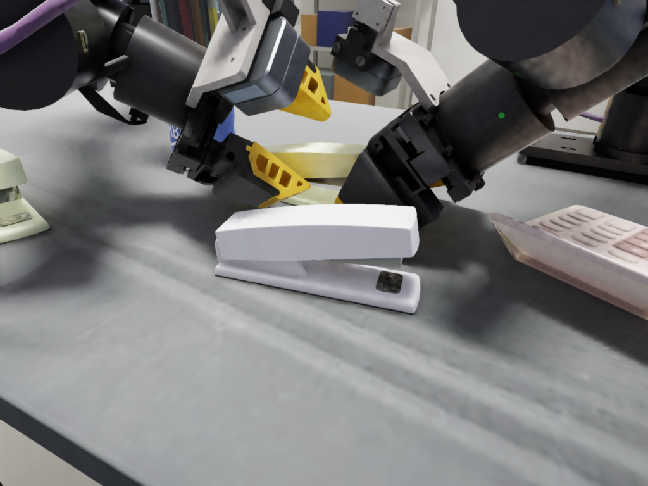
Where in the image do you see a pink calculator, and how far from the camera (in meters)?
[593,245], 0.260 meters

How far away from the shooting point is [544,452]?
163mm

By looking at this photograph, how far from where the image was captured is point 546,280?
0.26 m

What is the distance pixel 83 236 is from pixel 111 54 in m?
0.12

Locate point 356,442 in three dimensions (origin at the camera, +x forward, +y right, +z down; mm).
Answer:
(164, 13, 77)

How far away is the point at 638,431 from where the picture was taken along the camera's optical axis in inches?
6.77

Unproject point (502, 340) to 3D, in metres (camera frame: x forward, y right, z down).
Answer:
(0.216, 0.091, 0.049)

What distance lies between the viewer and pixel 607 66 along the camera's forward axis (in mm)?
182

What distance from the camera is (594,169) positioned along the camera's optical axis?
0.42m

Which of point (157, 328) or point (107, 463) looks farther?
point (157, 328)

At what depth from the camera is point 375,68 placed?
0.887 ft

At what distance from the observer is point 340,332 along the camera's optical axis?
0.22 meters

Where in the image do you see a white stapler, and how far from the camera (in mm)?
(271, 257), 240 mm

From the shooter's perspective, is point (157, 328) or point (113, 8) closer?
point (157, 328)

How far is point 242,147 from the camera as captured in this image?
0.27 meters

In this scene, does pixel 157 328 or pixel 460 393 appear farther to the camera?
pixel 157 328

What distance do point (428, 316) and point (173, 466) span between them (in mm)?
141

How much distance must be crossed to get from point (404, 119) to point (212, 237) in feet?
0.50

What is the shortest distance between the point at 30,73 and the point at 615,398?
0.961 feet
